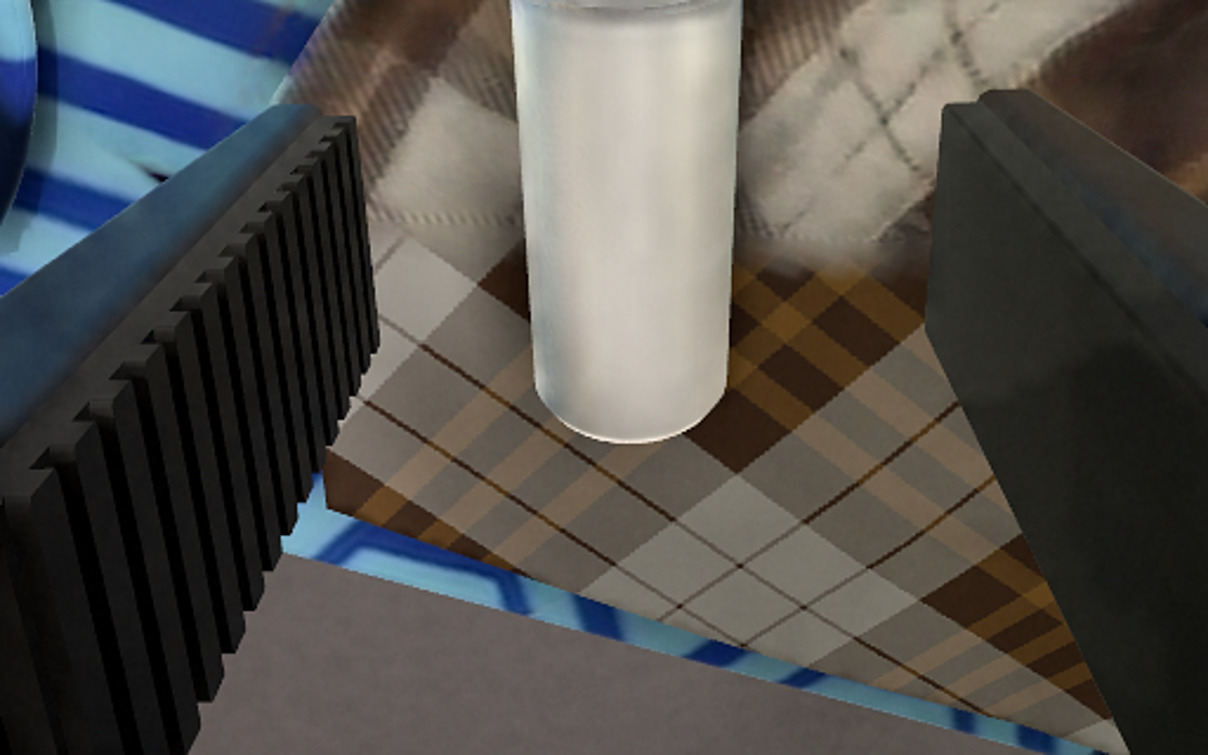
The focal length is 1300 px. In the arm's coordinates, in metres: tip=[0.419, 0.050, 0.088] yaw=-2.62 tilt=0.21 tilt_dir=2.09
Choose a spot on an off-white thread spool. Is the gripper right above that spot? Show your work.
Off-white thread spool: at (671, 102)
Spot straight below the gripper: (648, 65)
Gap right in the picture ≈ 0.002 m
Gap up in the picture ≈ -0.005 m
Picture right, in the arm's axes = (cos(yaw), sin(yaw)) = (cos(-2.62), sin(-2.62)) = (-0.867, -0.498)
Picture up, in the arm's axes = (-sin(yaw), cos(yaw)) = (0.498, -0.867)
Move = gap right × picture right + gap up × picture up = 0.002 × (-0.867, -0.498) + (-0.005) × (0.498, -0.867) = (-0.004, 0.003) m
Goal = tip + move = (0.419, 0.050) + (-0.004, 0.003) = (0.415, 0.053) m
Distance to move = √((-0.004)² + 0.003²) = 0.005 m
Lined up (within 0.02 m)? 0.005 < 0.02, so yes
